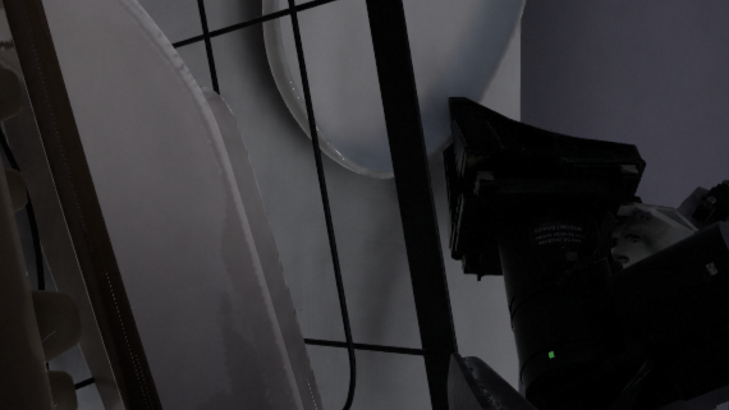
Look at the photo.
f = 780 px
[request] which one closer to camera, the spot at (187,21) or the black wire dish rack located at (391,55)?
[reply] It looks like the black wire dish rack located at (391,55) is nearer.
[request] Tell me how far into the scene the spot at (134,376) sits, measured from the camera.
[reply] Maybe 3.3 inches.
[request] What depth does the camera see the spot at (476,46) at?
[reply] Maybe 22.3 inches.
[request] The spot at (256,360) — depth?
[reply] Maybe 4.5 inches.
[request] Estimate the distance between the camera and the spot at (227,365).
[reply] 4.1 inches or so.
